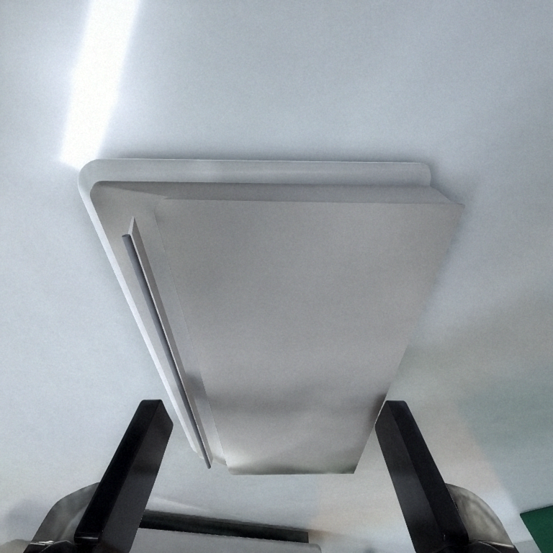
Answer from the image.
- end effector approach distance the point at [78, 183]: 0.5 centimetres
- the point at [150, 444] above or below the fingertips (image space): below
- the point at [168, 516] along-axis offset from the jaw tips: 1.7 centimetres
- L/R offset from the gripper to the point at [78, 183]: left: 5.3 centimetres
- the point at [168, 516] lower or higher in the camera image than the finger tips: lower
